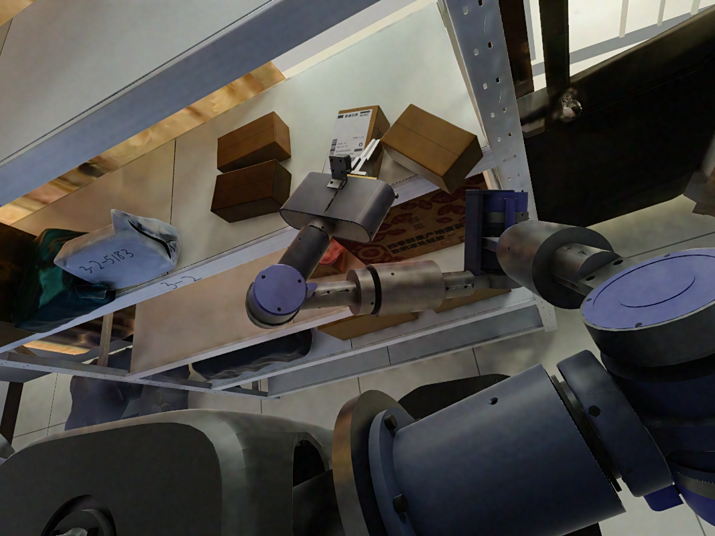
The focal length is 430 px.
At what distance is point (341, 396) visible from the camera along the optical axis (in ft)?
7.126

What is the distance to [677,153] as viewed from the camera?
149.5 centimetres

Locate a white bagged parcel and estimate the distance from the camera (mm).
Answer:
(111,258), 880 mm

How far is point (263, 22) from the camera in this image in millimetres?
456

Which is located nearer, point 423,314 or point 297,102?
point 297,102

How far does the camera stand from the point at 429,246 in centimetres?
117.2

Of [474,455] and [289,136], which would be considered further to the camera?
[289,136]

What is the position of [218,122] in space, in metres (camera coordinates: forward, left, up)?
(1.049, 0.336, 0.353)

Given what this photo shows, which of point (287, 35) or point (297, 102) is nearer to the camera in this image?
point (287, 35)

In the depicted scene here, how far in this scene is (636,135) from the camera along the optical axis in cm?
136.9

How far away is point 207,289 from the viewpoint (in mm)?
1551

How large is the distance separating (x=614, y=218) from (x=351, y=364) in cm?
139.5

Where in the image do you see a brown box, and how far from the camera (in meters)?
(229, 195), 0.847 meters

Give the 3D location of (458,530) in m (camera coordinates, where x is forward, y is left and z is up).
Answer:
(0.264, -0.063, -0.165)

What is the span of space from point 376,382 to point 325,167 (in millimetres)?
1553

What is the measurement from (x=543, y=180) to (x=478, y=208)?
1092 millimetres

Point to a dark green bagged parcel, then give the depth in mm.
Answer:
(48, 293), 937 mm

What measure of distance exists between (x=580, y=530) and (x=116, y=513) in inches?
13.26

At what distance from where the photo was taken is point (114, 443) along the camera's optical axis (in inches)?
13.27

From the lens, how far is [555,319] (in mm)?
1685
